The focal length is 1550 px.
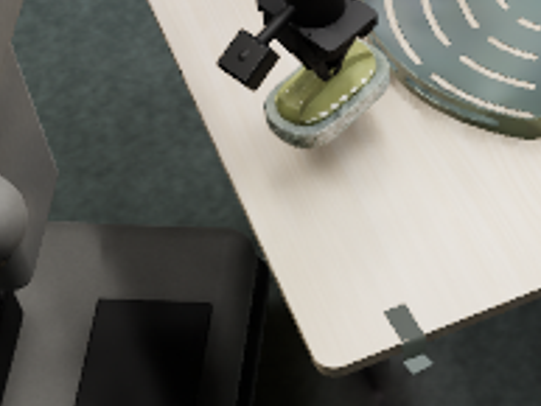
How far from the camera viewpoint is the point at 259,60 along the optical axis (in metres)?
1.380

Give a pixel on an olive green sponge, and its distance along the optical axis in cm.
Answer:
(298,107), 148.0 cm

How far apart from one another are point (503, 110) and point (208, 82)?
12.34 inches

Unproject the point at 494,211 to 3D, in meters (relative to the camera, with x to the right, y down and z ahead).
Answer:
(0.220, 0.008, 1.508)

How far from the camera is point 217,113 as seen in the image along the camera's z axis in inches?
63.80

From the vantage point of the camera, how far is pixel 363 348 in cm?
143.5

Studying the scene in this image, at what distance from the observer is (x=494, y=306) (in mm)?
1446

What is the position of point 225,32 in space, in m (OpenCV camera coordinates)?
(-0.048, -0.186, 1.687)

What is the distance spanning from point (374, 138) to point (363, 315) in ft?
0.693

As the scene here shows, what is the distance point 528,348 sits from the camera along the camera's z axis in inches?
84.18

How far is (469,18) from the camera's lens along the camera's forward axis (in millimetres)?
1661

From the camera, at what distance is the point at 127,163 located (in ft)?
7.900

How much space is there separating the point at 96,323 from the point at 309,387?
333mm

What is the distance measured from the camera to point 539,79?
1.598m
